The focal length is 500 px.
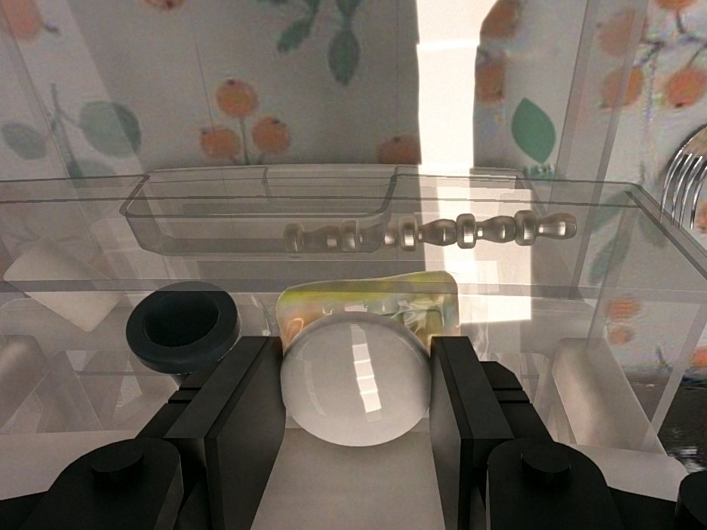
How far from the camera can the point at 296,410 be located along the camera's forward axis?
98 mm

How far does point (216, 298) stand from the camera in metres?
0.151

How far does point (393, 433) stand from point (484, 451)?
42 mm

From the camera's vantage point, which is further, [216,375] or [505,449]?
[216,375]

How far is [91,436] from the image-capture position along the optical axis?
0.124 meters

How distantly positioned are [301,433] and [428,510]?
0.035m

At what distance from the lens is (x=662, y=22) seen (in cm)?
22.5

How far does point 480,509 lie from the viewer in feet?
0.183

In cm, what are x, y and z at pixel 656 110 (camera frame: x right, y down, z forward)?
(15.6, -8.0, 24.6)

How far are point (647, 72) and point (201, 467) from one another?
268 millimetres

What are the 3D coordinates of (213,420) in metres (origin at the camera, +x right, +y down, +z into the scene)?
(-0.018, 0.020, 0.066)

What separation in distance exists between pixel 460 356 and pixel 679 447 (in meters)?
0.369

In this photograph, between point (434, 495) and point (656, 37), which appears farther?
point (656, 37)

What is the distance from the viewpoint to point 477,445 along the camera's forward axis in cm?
6.0

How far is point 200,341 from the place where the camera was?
0.140m

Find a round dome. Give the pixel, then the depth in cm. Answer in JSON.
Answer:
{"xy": [358, 356], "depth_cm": 9.1}

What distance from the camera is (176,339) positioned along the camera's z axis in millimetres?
162

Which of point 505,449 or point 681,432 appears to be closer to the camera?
point 505,449
